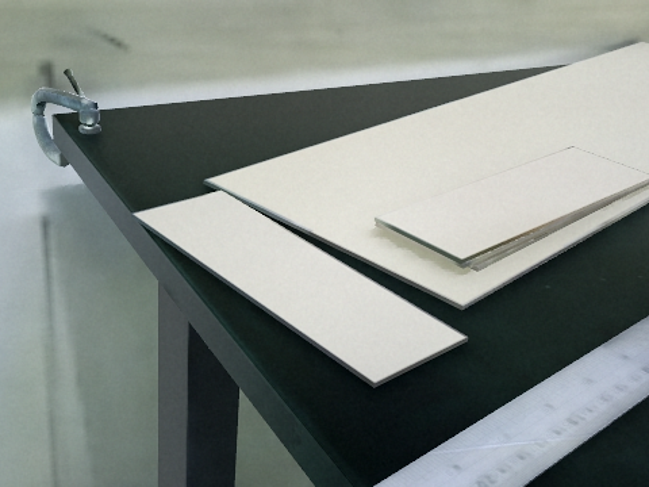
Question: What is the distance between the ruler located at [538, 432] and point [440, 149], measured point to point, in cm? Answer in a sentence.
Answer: The Euclidean distance from the ruler located at [538, 432] to point [440, 149] measures 25 centimetres.

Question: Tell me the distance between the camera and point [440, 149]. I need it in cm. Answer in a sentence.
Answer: Point [440, 149] is at a depth of 53 centimetres.

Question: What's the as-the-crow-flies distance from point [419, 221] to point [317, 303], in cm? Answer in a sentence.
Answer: Point [419, 221] and point [317, 303] are 8 centimetres apart.

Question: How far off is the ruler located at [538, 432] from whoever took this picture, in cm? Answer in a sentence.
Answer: The distance between the lens and the ruler located at [538, 432] is 30 centimetres.

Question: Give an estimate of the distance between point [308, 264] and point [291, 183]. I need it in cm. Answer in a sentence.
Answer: The actual distance between point [308, 264] and point [291, 183] is close to 9 centimetres.

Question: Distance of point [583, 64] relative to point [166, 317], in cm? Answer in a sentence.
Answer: Taking depth into account, point [166, 317] and point [583, 64] are 39 centimetres apart.

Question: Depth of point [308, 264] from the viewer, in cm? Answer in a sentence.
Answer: The distance between the camera and point [308, 264] comes out to 39 centimetres.

